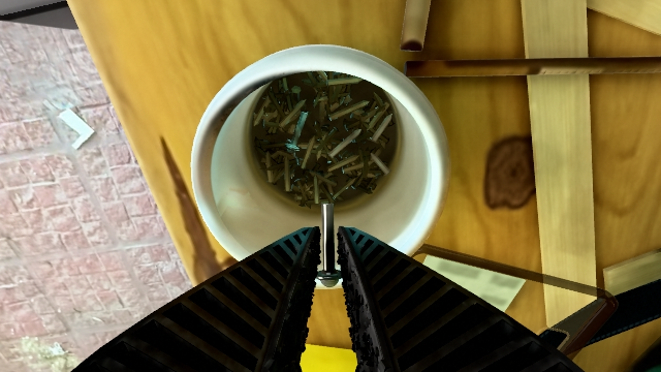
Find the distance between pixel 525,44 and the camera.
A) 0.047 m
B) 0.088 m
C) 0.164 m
C)
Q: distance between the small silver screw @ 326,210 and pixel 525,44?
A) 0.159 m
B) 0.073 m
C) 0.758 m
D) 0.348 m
A)
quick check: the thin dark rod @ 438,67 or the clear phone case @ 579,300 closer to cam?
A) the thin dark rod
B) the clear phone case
A)
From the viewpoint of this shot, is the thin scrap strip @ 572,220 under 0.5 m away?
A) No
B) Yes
B)
